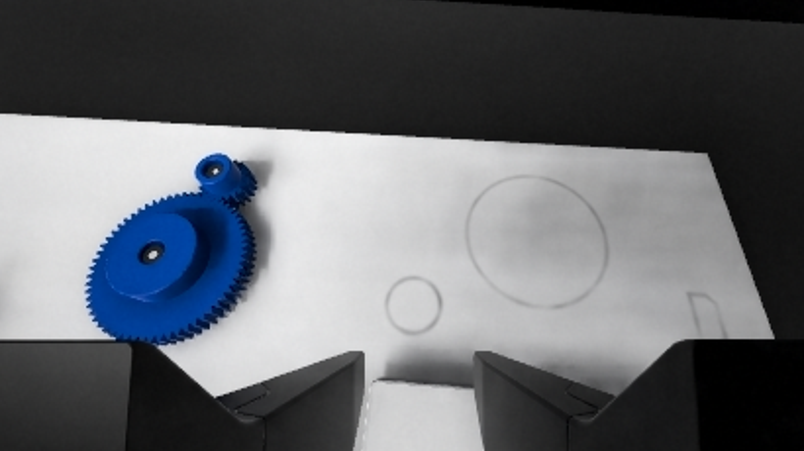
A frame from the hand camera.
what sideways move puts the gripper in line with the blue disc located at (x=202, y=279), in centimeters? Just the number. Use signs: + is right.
-8.5
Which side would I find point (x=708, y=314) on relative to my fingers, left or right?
right
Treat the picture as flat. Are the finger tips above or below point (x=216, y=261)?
below
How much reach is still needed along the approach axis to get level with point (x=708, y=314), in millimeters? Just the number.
53
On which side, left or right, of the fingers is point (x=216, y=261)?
left
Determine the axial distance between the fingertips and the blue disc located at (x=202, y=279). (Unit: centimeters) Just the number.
5.0
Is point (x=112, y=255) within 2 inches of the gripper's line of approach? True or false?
false
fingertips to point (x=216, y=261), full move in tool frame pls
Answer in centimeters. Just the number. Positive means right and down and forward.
-8.2, -2.2, 5.3
